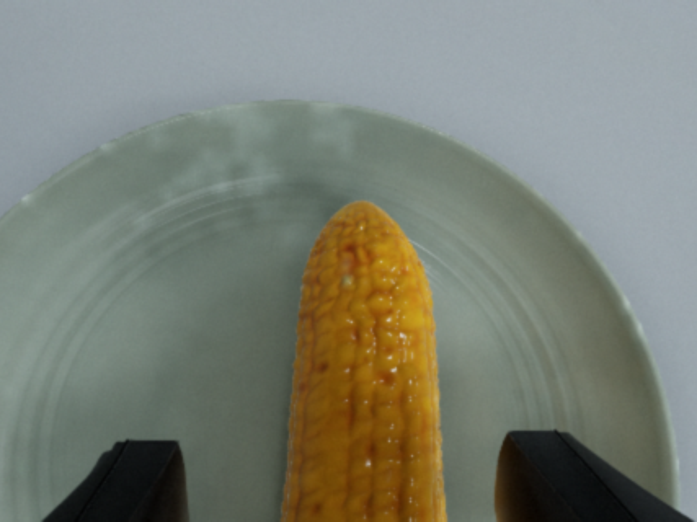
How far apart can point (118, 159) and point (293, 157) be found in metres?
0.05

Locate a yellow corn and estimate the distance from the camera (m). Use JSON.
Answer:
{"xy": [368, 406], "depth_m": 0.126}

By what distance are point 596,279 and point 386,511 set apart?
0.09 meters

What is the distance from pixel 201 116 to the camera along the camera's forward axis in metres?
0.18

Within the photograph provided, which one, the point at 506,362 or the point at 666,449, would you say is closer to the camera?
the point at 666,449

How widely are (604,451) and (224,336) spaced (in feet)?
0.36

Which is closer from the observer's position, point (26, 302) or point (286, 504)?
point (286, 504)

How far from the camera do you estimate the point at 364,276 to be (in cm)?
14.0

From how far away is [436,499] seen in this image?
12.2 cm

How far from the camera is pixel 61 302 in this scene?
0.17m

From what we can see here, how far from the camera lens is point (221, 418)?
163 mm

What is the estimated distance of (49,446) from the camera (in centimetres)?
16.0

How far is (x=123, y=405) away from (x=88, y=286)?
0.04m

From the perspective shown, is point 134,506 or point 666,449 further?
point 666,449

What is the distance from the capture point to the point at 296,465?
0.13m

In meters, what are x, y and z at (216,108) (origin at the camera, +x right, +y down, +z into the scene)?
(-0.041, -0.047, 0.178)

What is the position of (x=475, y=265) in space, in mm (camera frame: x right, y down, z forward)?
(40, 1, 181)

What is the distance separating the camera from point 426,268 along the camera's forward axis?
0.18 m
